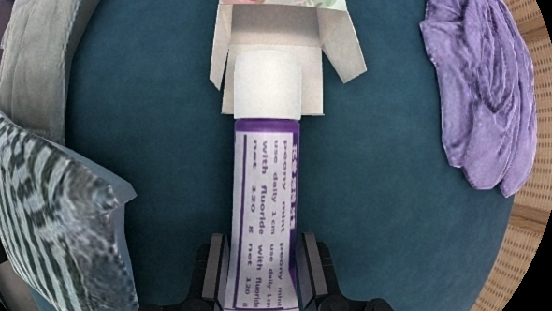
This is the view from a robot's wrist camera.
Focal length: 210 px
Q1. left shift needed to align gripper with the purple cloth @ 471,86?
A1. no

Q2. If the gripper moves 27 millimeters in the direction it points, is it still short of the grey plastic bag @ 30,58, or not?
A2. yes

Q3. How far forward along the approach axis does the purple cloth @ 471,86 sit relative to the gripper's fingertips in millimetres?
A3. 41 millimeters

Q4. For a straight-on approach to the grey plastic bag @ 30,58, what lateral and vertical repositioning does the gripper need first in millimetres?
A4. 195 millimeters to the left and 110 millimeters up

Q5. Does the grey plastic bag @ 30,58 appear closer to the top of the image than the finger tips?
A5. yes

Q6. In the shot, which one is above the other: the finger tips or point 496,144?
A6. point 496,144

